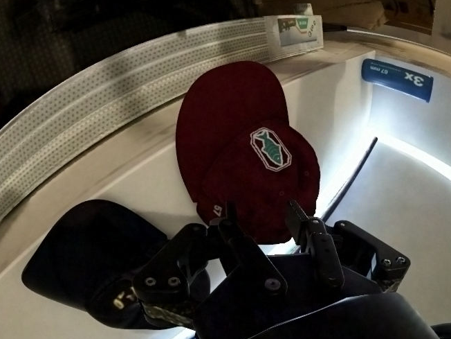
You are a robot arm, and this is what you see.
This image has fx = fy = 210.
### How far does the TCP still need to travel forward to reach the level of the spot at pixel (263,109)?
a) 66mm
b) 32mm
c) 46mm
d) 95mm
d)

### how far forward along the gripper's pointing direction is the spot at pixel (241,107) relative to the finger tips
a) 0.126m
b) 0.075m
b)

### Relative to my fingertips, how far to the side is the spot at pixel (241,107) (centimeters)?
Left by 1.1cm

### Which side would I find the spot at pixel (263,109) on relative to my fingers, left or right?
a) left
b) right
b)

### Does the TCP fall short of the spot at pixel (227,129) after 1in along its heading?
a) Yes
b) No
a)

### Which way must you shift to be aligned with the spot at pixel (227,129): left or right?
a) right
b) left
b)

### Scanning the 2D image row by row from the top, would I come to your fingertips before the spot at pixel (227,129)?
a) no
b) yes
a)

